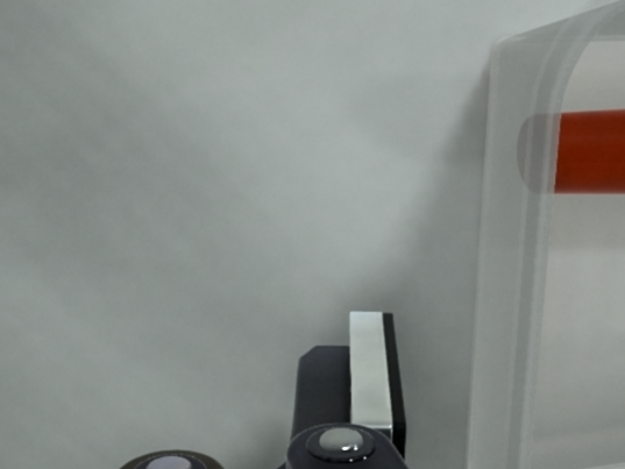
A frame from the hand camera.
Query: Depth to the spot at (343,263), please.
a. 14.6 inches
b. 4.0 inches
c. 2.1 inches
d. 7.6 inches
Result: d. 7.6 inches
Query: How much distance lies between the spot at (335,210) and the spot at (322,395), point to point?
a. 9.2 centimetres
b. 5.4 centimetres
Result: b. 5.4 centimetres
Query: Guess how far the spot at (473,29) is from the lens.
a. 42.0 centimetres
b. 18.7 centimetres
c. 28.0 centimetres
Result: b. 18.7 centimetres
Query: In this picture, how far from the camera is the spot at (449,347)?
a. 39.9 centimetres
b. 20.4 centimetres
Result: b. 20.4 centimetres
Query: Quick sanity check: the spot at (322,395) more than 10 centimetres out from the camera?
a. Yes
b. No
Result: a. Yes
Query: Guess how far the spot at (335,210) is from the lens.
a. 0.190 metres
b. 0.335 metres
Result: a. 0.190 metres
